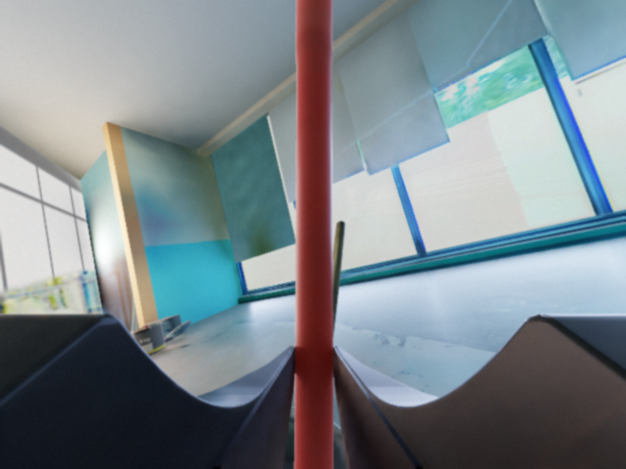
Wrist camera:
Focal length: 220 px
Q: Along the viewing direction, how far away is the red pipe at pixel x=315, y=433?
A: 4.1 in.
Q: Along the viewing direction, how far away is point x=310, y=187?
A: 4.4 in.
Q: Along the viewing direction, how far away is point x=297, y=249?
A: 4.5 in.
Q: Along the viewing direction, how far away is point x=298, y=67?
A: 4.7 in.
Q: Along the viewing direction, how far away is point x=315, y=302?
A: 4.2 in.
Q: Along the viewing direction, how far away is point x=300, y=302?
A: 4.3 in.
